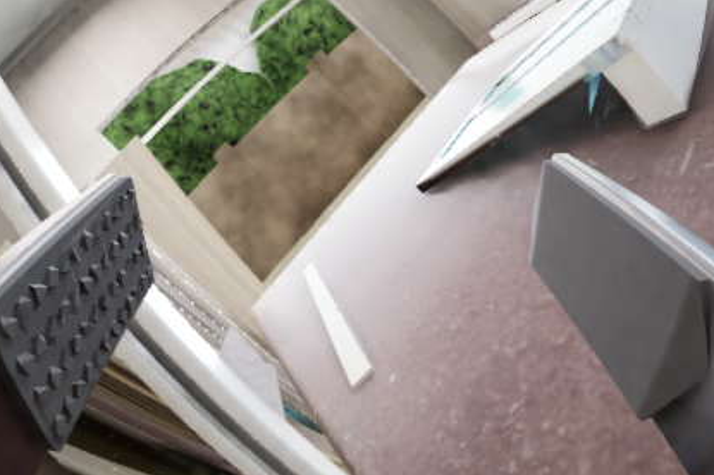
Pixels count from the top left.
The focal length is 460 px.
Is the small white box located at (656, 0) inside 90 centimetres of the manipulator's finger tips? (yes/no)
yes

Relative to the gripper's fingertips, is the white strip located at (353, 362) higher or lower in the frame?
lower

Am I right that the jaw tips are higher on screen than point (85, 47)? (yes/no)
no

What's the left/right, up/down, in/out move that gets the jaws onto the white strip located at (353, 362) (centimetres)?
right by 1.9 centimetres; down by 31.0 centimetres; forward by 30.4 centimetres

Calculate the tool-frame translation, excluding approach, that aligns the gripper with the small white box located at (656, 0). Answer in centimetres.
right by 31.5 centimetres; up by 9.4 centimetres

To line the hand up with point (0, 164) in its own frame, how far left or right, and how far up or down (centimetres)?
left by 18.5 centimetres; down by 1.6 centimetres

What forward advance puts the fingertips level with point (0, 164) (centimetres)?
~11.9 centimetres

